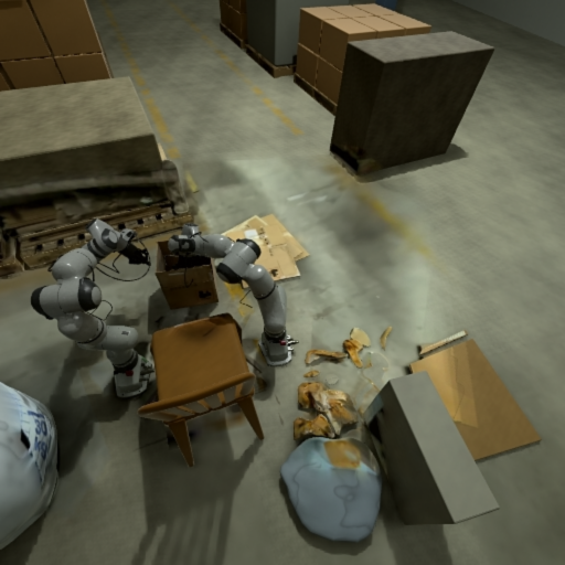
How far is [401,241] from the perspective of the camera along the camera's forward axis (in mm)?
2364

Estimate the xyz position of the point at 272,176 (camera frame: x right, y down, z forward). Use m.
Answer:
(-0.096, -0.971, 2.836)

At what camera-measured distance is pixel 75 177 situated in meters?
1.88

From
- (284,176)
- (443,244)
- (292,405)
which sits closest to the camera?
(292,405)

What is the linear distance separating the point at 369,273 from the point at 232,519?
157.8 centimetres

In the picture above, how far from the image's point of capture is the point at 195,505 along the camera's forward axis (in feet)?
4.30

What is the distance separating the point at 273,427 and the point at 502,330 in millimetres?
1504

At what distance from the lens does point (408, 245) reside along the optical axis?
2337mm

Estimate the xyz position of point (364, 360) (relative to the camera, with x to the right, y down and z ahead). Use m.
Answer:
(0.462, 0.437, 1.749)

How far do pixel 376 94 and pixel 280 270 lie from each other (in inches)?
60.55

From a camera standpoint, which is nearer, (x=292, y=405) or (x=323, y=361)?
(x=292, y=405)

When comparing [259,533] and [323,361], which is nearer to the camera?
[259,533]

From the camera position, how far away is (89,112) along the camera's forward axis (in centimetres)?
202.3

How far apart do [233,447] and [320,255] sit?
1.34 metres

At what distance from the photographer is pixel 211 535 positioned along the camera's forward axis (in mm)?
1253

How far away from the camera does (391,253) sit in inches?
89.77

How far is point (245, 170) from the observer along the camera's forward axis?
2.88 meters
